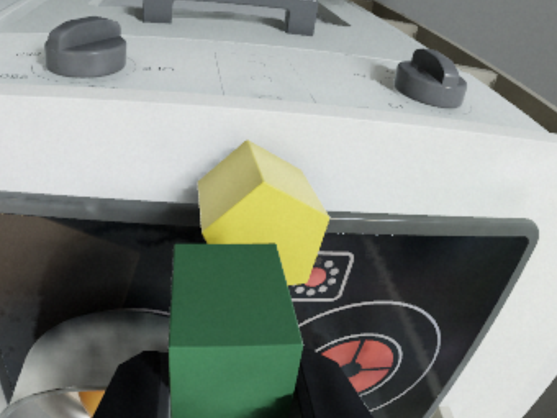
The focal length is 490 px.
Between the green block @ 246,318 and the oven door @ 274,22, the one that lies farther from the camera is the oven door.
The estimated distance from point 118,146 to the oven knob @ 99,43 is 0.066 m.
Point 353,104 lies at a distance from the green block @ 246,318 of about 0.145 m.
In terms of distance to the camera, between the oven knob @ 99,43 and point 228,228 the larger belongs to the oven knob @ 99,43.
